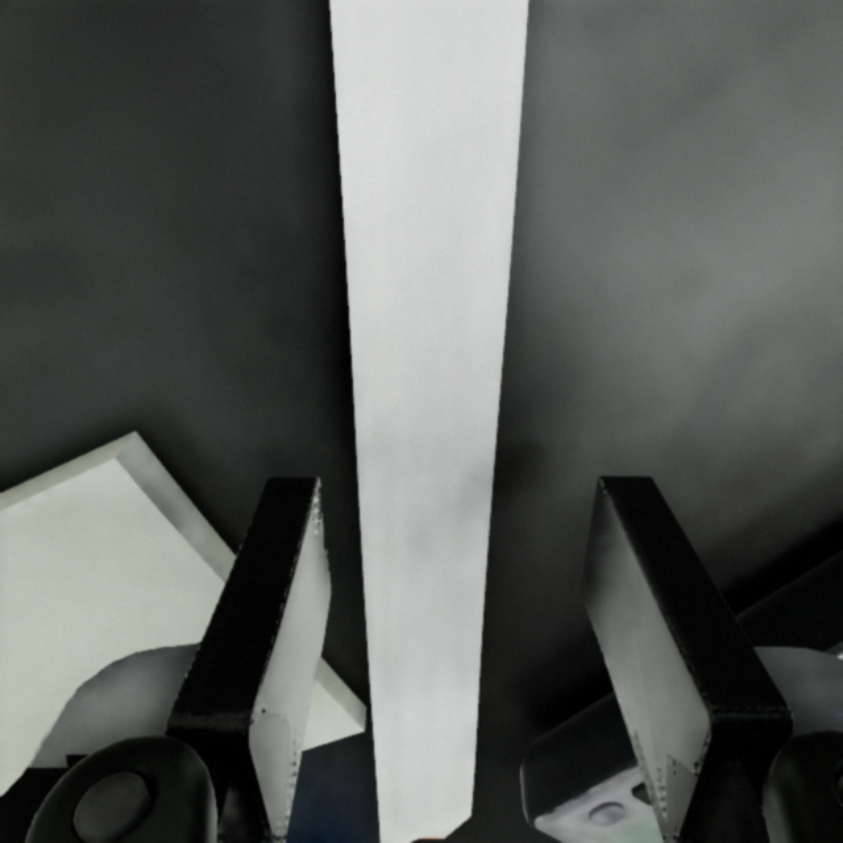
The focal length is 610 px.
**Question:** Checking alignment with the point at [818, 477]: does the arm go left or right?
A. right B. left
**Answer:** A

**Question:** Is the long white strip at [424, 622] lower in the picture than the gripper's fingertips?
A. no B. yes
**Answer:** B

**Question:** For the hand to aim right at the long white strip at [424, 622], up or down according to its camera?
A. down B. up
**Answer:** A

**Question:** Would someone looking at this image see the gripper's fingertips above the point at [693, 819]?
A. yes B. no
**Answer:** A

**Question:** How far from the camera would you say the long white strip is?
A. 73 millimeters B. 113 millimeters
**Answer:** B

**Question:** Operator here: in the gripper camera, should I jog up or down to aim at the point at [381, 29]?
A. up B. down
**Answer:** A

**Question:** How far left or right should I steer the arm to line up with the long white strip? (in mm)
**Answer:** 5 millimeters to the left

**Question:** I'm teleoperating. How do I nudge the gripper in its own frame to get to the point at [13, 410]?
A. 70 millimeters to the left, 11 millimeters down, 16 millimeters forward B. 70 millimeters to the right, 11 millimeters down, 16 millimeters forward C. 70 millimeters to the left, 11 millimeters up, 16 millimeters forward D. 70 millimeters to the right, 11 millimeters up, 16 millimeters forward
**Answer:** C

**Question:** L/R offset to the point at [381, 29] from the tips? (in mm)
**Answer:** 10 millimeters to the left

